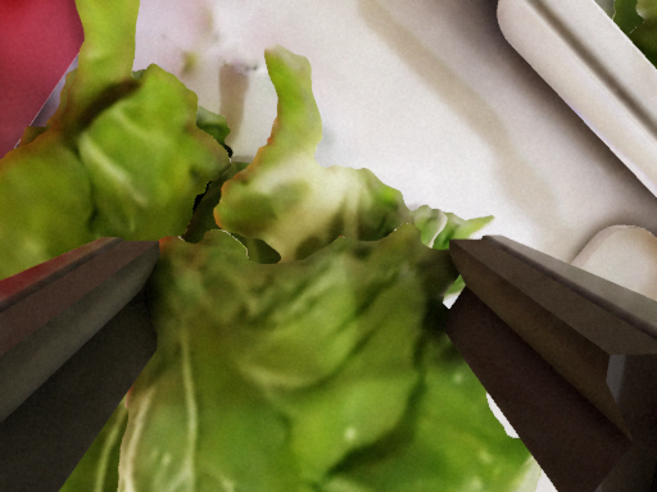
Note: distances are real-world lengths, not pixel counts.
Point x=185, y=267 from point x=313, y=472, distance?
~2.0 inches.

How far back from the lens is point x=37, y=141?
~5.5 inches.

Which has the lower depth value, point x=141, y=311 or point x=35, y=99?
Point x=141, y=311.

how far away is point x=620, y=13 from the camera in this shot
~7.3 inches.

